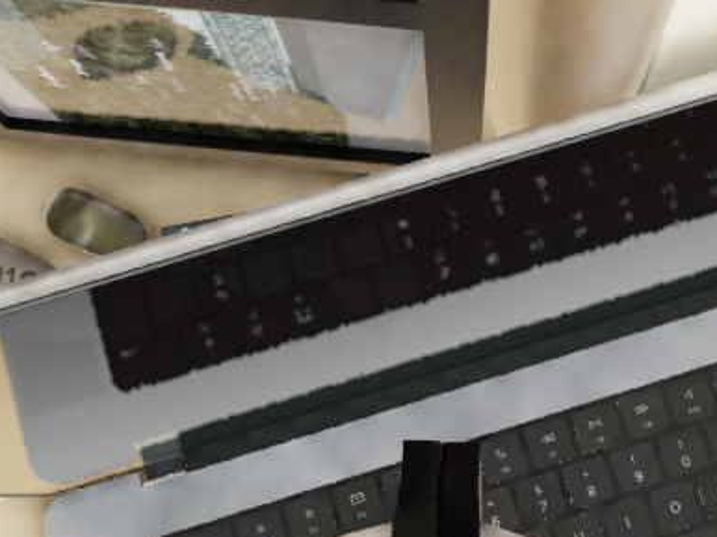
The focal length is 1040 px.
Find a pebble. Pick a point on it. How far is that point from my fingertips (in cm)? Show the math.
Where the fingertips would meet: at (442, 492), depth ≈ 18.6 cm
Pebble: at (77, 223), depth ≈ 40.0 cm
Ahead = object depth - fingertip depth = 40.0 - 18.6 = 21.4 cm
Right of the fingertips ≈ -14.6 cm
Down from the fingertips ≈ -6.9 cm
Straight-line distance = √(ahead² + right² + down²) = √(21.4² + (-14.6)² + (-6.9)²) = 26.8 cm
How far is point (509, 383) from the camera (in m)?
0.403
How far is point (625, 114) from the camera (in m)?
0.168
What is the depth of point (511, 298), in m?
0.293
